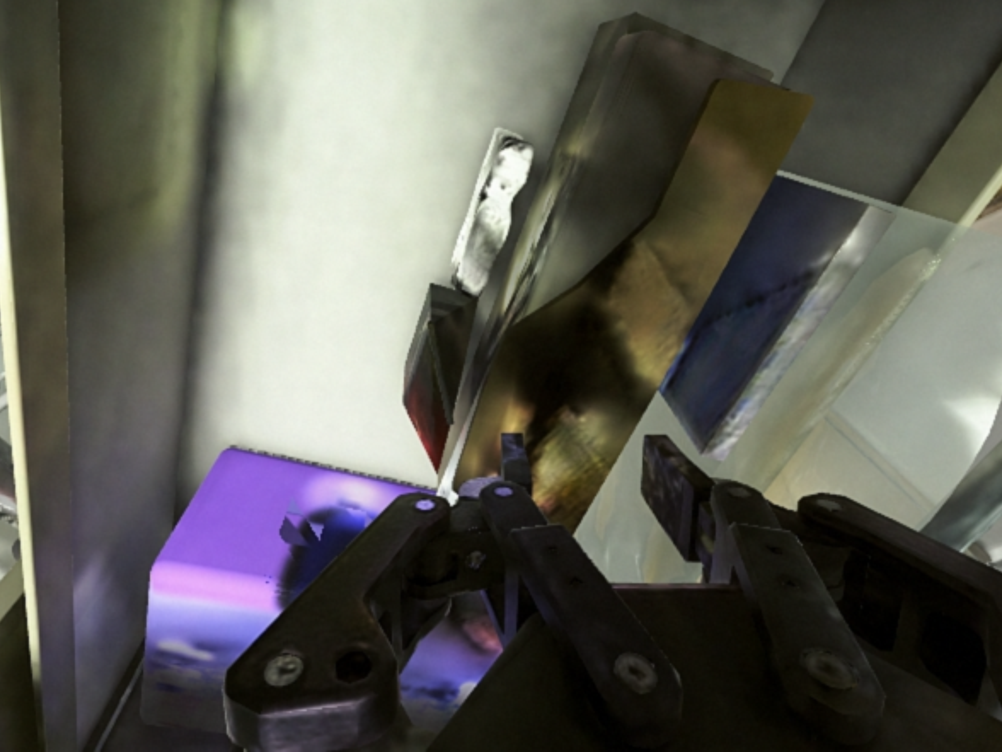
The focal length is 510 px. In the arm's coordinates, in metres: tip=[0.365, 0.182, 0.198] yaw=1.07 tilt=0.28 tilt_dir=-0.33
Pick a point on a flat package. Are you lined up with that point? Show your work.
Flat package: pixel (656, 294)
Going straight down, the gripper lands at: (534, 321)
Gap right in the image ~ 0.060 m
Gap up in the image ~ 0.016 m
Image right, in the arm's axes = (cos(yaw), sin(yaw)) = (cos(1.07), sin(1.07)) = (0.480, 0.877)
Image up, in the arm's axes = (-sin(yaw), cos(yaw)) = (-0.877, 0.480)
Move = gap right * image right + gap up * image up = 0.060 * (0.480, 0.877) + 0.016 * (-0.877, 0.480) = (0.015, 0.060) m
New position = tip + move = (0.365, 0.182) + (0.015, 0.060) = (0.380, 0.242) m
Length of the move = sqrt(0.015**2 + 0.060**2) = 0.062 m
Lined up (within 0.02 m)? 0.062 >= 0.02, so no
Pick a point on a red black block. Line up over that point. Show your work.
Red black block: pixel (450, 335)
Going straight down, the gripper lands at: (534, 321)
Gap right in the image ~ -0.044 m
Gap up in the image ~ -0.022 m
Image right, in the arm's axes = (cos(yaw), sin(yaw)) = (cos(1.07), sin(1.07)) = (0.480, 0.877)
Image up, in the arm's axes = (-sin(yaw), cos(yaw)) = (-0.877, 0.480)
Move = gap right * image right + gap up * image up = -0.044 * (0.480, 0.877) + (-0.022) * (-0.877, 0.480) = (-0.002, -0.049) m
New position = tip + move = (0.365, 0.182) + (-0.002, -0.049) = (0.363, 0.133) m
Length of the move = sqrt((-0.002)**2 + (-0.049)**2) = 0.049 m
Lined up before moving (within 0.02 m)? 0.049 >= 0.02, so no
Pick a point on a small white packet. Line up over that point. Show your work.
Small white packet: pixel (513, 161)
Going straight down, the gripper lands at: (534, 321)
Gap right in the image ~ -0.007 m
Gap up in the image ~ 0.070 m
Image right, in the arm's axes = (cos(yaw), sin(yaw)) = (cos(1.07), sin(1.07)) = (0.480, 0.877)
Image up, in the arm's axes = (-sin(yaw), cos(yaw)) = (-0.877, 0.480)
Move = gap right * image right + gap up * image up = -0.007 * (0.480, 0.877) + 0.070 * (-0.877, 0.480) = (-0.065, 0.027) m
New position = tip + move = (0.365, 0.182) + (-0.065, 0.027) = (0.300, 0.209) m
Length of the move = sqrt((-0.065)**2 + 0.027**2) = 0.070 m
Lined up before moving (within 0.02 m)? 0.070 >= 0.02, so no
